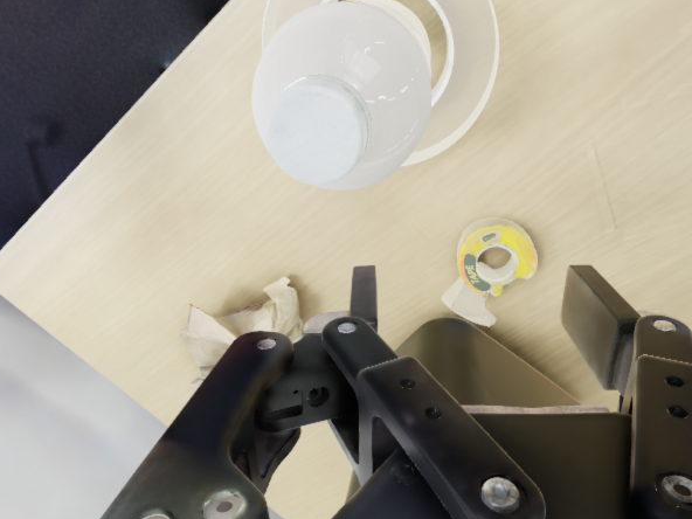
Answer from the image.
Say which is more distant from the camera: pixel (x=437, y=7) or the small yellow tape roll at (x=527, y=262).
The small yellow tape roll at (x=527, y=262).
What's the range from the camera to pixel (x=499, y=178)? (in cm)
~32.9 cm.
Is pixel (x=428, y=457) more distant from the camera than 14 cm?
No.
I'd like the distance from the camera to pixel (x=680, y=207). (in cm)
~32.0 cm.
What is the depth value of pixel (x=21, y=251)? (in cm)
~41.4 cm.
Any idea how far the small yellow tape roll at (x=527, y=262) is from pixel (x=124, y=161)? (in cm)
~28.7 cm.
